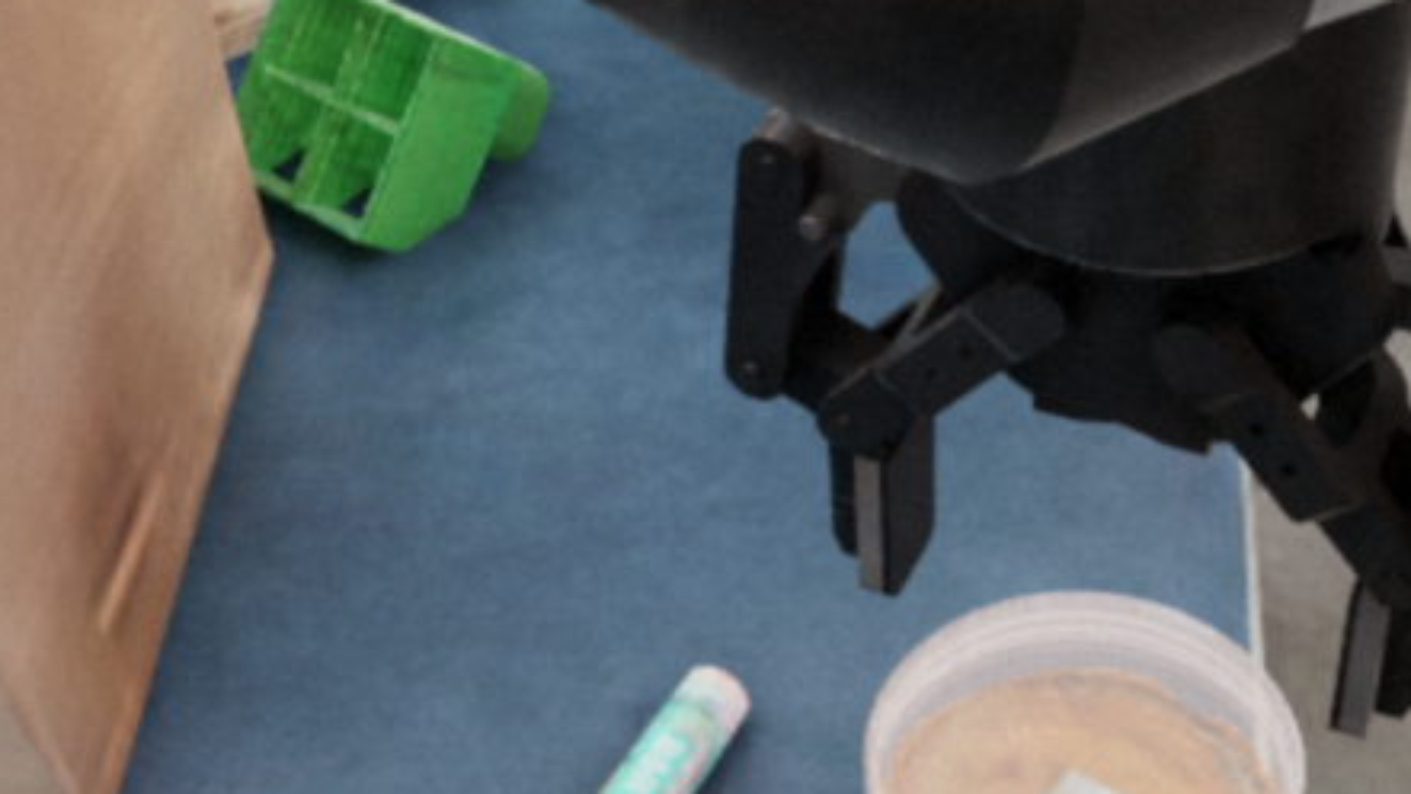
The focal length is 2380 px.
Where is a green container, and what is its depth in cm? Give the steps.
Position in the image: (379, 56)
Endpoints: (250, 64), (479, 170)
Span in pixels = sqrt((479 - 250)^2 + (170 - 64)^2) = 252 px
Actual span ≈ 7.2 cm
Distance = focal length * actual span / span in pixels = 2380 * 7.2 / 252 = 68.0 cm
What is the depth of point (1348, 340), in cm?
36.9
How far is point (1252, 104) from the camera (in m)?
0.325
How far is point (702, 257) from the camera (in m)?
0.667
